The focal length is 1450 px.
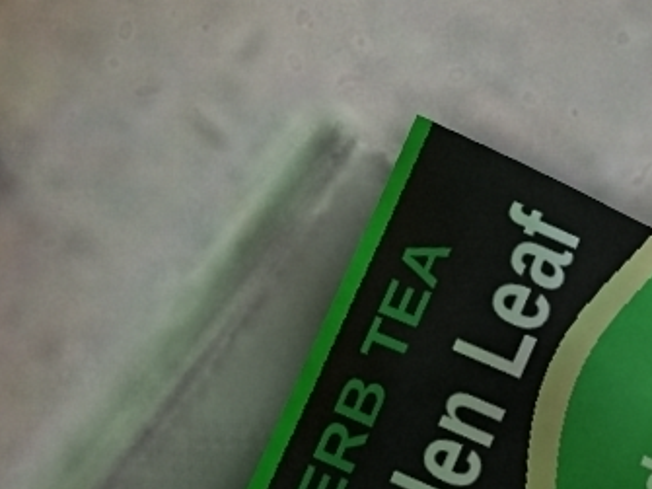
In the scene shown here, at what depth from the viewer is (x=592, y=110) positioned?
178 mm

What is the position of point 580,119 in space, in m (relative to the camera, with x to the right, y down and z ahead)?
(0.031, -0.015, 0.178)

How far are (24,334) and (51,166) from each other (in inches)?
0.82

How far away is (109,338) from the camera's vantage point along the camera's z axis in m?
0.175

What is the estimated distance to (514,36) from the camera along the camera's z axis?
0.589ft

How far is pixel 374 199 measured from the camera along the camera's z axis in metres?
0.177

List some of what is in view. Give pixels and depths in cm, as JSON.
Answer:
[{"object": "green packet", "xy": [501, 408], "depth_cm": 16.7}]

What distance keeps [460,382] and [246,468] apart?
0.028m

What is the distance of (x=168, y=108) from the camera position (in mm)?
180

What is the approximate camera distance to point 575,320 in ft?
0.551

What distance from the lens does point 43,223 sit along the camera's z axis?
17.8cm

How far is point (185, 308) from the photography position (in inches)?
6.91

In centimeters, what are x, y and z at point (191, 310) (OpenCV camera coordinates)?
(-1.6, 0.8, 17.6)

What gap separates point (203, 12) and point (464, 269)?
0.046 m
